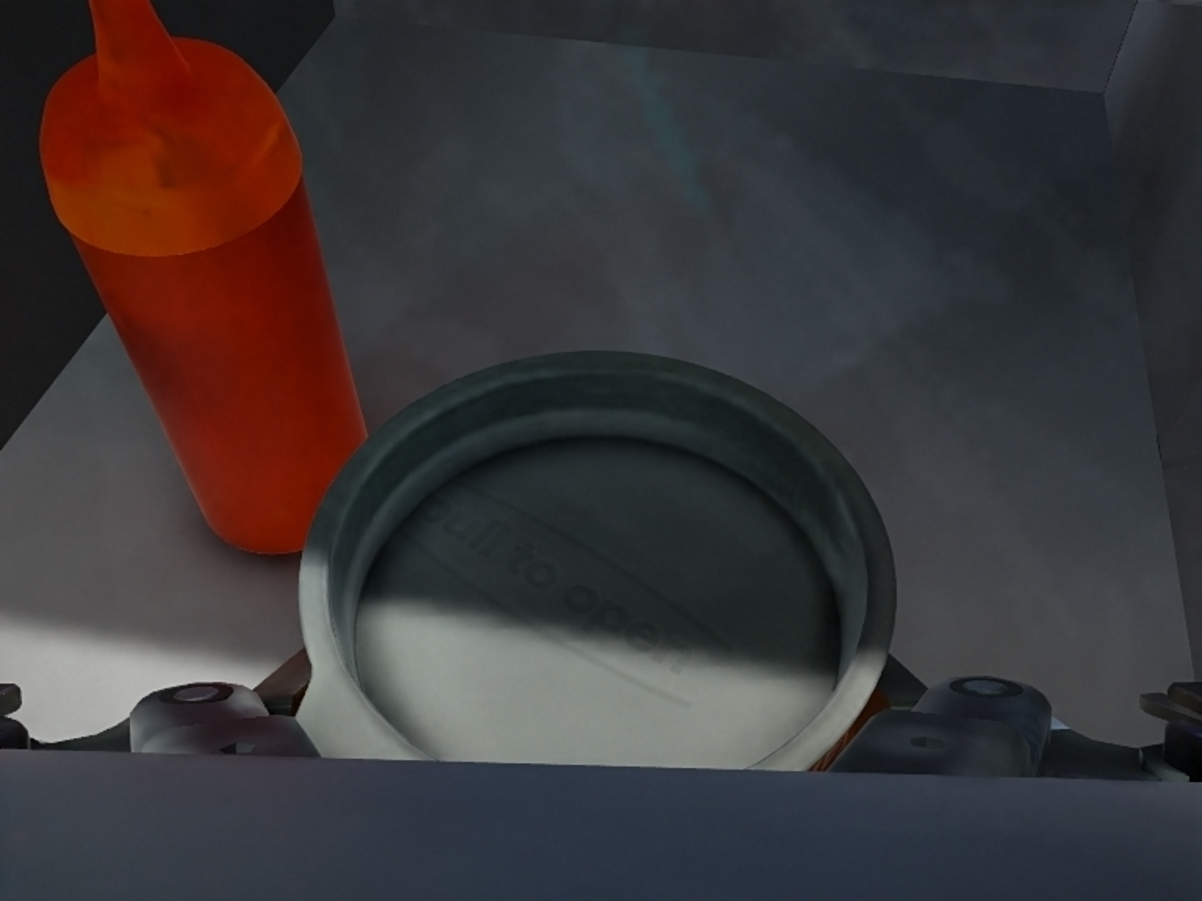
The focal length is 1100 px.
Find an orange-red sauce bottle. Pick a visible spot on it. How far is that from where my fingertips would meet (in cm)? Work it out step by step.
Where the fingertips would meet: at (598, 695), depth ≈ 15.6 cm
Orange-red sauce bottle: at (287, 419), depth ≈ 18.3 cm
Forward = object depth - fingertip depth = 18.3 - 15.6 = 2.7 cm
Right of the fingertips ≈ -5.2 cm
Down from the fingertips ≈ -4.0 cm
Distance = sqrt(forward^2 + right^2 + down^2) = sqrt(2.7^2 + (-5.2)^2 + (-4.0)^2) = 7.1 cm
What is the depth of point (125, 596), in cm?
20.6
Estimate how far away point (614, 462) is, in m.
0.15
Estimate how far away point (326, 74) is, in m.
0.33
